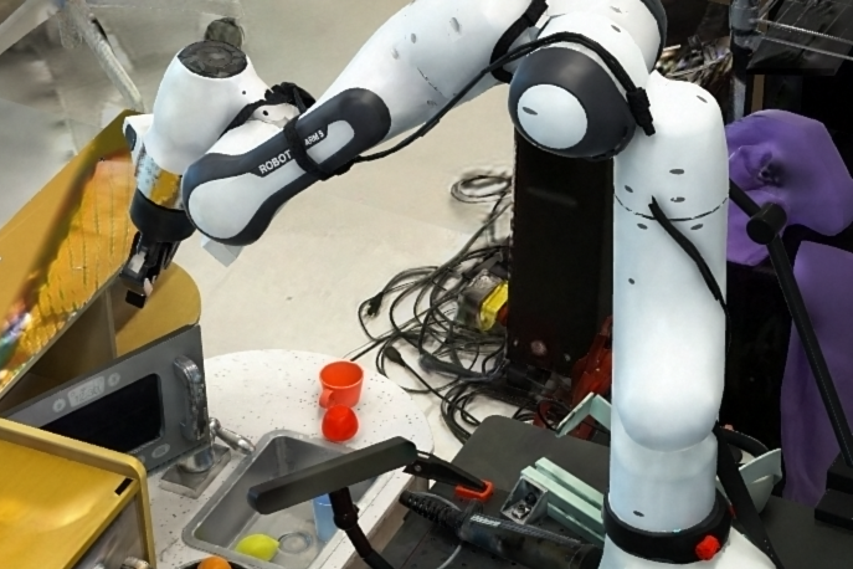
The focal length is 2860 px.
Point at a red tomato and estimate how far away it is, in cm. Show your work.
Pixel: (338, 426)
Edges: (321, 423), (358, 423)
Size in pixels = 358 - 321 = 37 px
Real size ≈ 4.7 cm
Depth = focal length · real size / size in pixels = 2860 · 4.7 / 37 = 363.3 cm
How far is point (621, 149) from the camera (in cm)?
266.4
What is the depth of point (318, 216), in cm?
504.8
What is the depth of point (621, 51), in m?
2.650
